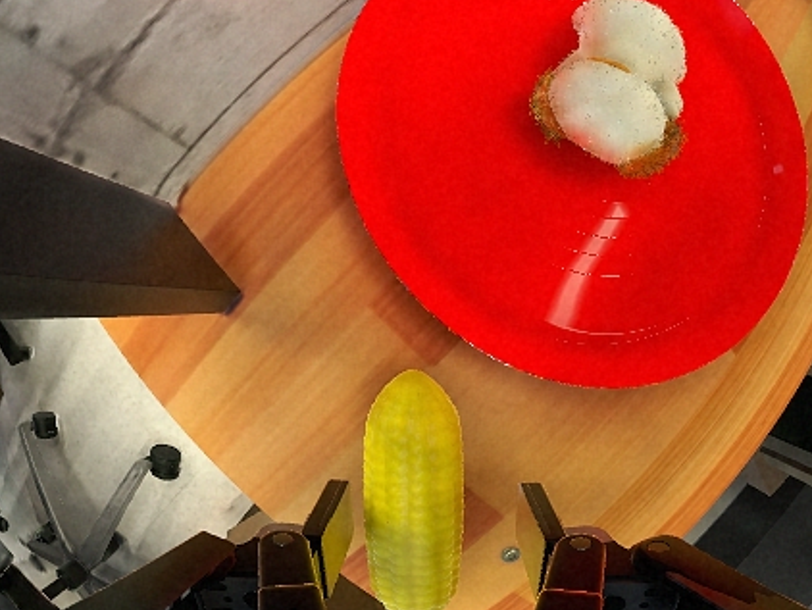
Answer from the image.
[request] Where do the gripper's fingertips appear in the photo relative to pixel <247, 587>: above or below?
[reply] Above.
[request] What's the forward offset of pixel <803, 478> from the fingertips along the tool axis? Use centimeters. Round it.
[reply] 6 cm.
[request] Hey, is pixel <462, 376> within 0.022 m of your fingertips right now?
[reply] No.
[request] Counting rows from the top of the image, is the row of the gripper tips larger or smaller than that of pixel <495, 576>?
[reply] Smaller.
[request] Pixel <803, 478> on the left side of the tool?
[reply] No.
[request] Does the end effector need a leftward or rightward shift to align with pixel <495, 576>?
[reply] Right.
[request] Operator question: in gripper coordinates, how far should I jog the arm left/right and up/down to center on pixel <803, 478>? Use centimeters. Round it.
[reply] Right 24 cm; down 6 cm.
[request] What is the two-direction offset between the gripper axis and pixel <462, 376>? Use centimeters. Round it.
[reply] Right 1 cm; up 4 cm.
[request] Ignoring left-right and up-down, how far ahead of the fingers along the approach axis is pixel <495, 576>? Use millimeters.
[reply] 11 mm.
